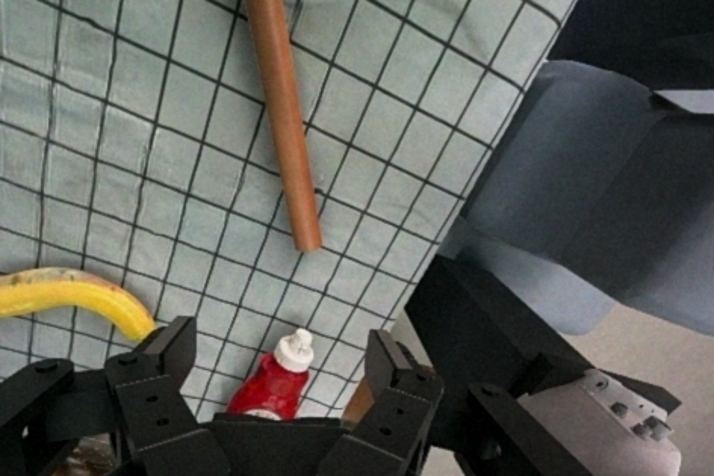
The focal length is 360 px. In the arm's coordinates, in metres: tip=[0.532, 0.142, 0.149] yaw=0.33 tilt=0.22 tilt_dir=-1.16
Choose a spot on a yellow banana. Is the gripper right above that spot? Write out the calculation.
Yellow banana: at (43, 293)
Spot straight below the gripper: (289, 216)
Offset right in the picture ~ -0.217 m
Offset up in the picture ~ -0.091 m
Picture right, in the arm's axes = (cos(yaw), sin(yaw)) = (cos(0.33), sin(0.33)) = (0.946, 0.324)
Picture up, in the arm's axes = (-sin(yaw), cos(yaw)) = (-0.324, 0.946)
Move = offset right * picture right + offset up * picture up = -0.217 * (0.946, 0.324) + (-0.091) * (-0.324, 0.946) = (-0.176, -0.156) m
Goal = tip + move = (0.532, 0.142) + (-0.176, -0.156) = (0.356, -0.014) m
Length of the move = sqrt((-0.176)**2 + (-0.156)**2) = 0.235 m
Lined up (within 0.02 m)? 0.235 >= 0.02, so no
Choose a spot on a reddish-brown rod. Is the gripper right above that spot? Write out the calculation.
Reddish-brown rod: at (285, 112)
Spot straight below the gripper: (289, 216)
Offset right in the picture ~ -0.009 m
Offset up in the picture ~ 0.081 m
Picture right, in the arm's axes = (cos(yaw), sin(yaw)) = (cos(0.33), sin(0.33)) = (0.946, 0.324)
Picture up, in the arm's axes = (-sin(yaw), cos(yaw)) = (-0.324, 0.946)
Move = offset right * picture right + offset up * picture up = -0.009 * (0.946, 0.324) + 0.081 * (-0.324, 0.946) = (-0.035, 0.074) m
Goal = tip + move = (0.532, 0.142) + (-0.035, 0.074) = (0.497, 0.216) m
Length of the move = sqrt((-0.035)**2 + 0.074**2) = 0.082 m
Lined up (within 0.02 m)? 0.082 >= 0.02, so no
